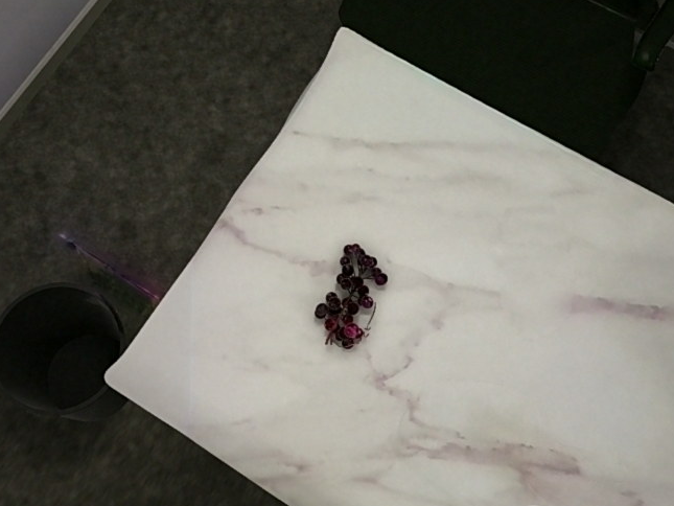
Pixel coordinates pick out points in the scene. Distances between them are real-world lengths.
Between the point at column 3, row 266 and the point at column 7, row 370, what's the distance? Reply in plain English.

Straight-line distance, the point at column 3, row 266 to the point at column 7, row 370: 0.37 m.

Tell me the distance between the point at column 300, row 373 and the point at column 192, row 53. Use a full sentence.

The point at column 300, row 373 and the point at column 192, row 53 sit about 1.21 m from each other.

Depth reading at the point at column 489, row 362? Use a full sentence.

From the viewpoint of this photo, the point at column 489, row 362 is 1.32 m away.

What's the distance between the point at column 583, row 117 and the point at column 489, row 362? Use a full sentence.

The distance of the point at column 583, row 117 from the point at column 489, row 362 is about 0.64 m.

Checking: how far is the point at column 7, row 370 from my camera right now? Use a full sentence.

From where the picture was taken, the point at column 7, row 370 is about 1.83 m away.

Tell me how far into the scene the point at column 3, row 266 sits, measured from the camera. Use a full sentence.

The distance between the camera and the point at column 3, row 266 comes out to 2.12 m.

